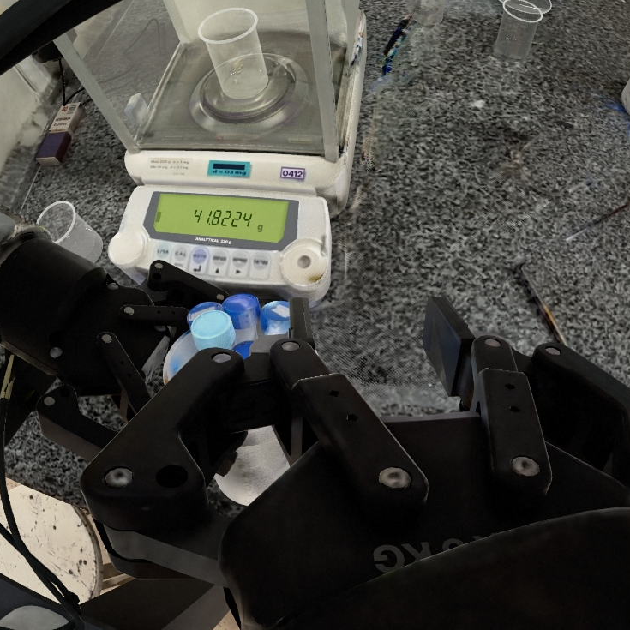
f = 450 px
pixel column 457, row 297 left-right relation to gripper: right
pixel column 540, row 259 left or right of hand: right
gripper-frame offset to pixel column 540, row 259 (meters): right: 0.225; down: 0.046; forward: 0.236
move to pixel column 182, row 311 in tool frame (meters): left: 0.094; down: 0.040; forward: 0.094
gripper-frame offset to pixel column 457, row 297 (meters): right: 0.130; down: 0.082; forward: 0.221
